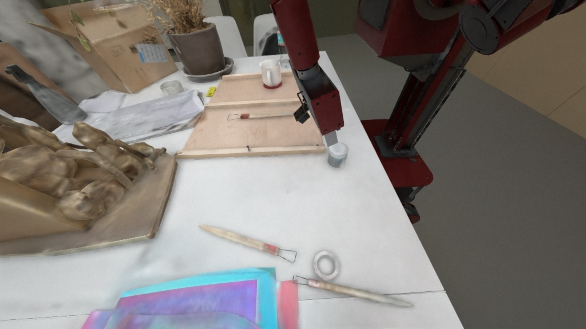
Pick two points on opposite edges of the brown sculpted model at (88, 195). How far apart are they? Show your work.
Real size ≈ 25.8 cm
Endpoints: (88, 125), (88, 250)
Apparent size = 250 − 125 = 125 px
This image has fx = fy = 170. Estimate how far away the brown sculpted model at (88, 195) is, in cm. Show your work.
Depth = focal length × real size ÷ apparent size = 170 × 25.8 ÷ 125 = 35.1 cm
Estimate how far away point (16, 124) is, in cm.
35.6
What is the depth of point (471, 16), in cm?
24.6
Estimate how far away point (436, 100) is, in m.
0.725
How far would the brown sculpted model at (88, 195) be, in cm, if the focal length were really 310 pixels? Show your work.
Depth = focal length × real size ÷ apparent size = 310 × 25.8 ÷ 125 = 64.0 cm
